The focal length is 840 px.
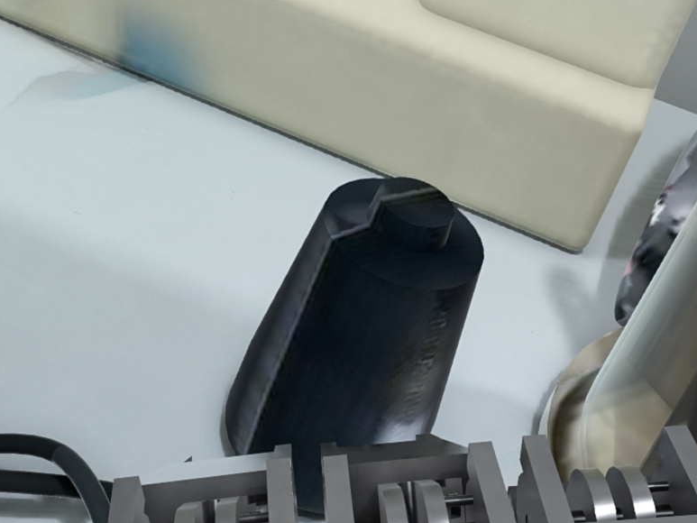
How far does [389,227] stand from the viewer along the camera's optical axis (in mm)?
226

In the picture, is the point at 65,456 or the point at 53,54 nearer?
the point at 65,456

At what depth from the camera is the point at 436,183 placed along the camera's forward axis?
40.5cm

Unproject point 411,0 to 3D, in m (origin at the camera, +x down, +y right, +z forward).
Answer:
(-0.124, 0.030, 0.396)

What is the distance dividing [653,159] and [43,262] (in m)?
0.33

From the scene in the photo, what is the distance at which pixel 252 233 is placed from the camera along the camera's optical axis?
0.37 m

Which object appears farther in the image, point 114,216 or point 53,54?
point 53,54

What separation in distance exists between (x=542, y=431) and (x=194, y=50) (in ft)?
0.82

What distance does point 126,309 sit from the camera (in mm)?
325

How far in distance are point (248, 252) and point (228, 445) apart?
98mm

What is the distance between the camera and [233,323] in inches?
12.98

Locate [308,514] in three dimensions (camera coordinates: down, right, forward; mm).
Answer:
(82, -13, 275)

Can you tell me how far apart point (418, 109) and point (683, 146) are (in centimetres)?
20.1

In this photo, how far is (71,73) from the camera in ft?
1.43

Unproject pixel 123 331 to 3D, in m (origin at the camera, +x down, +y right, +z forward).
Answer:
(0.026, -0.084, 0.317)

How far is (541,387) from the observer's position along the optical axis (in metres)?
0.33

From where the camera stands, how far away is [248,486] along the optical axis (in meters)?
0.13

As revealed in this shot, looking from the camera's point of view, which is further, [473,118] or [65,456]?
[473,118]

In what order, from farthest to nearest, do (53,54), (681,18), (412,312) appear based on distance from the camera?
(53,54)
(681,18)
(412,312)

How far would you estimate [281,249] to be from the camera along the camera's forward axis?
366mm

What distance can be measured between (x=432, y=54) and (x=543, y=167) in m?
0.07

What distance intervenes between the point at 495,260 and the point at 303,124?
0.384 ft

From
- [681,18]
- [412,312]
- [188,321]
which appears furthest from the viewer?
[681,18]
